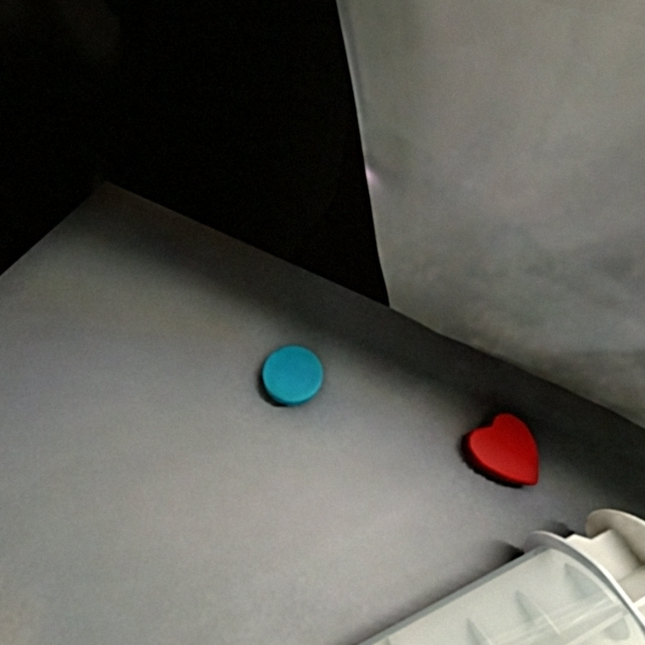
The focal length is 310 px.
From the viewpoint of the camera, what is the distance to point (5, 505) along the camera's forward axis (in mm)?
207

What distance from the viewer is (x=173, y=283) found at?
0.328 meters

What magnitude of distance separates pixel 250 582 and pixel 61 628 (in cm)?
13.3

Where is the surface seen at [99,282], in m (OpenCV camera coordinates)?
(-0.238, -0.039, 0.320)

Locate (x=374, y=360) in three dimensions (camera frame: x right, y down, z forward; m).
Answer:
(0.050, 0.041, 0.304)

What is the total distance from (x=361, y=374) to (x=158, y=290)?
0.745 ft

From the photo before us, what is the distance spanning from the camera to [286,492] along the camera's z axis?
234 mm

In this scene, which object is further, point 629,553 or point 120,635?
point 629,553

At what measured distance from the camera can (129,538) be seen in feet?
0.672

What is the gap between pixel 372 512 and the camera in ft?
0.764

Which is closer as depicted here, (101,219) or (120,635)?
(120,635)

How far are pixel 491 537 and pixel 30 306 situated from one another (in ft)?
1.554

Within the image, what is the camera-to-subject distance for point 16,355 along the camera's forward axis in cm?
27.0

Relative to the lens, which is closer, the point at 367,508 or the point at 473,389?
the point at 367,508

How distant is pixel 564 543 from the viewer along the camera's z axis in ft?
0.616

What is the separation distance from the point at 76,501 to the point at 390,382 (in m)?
0.284

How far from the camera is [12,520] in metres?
0.202
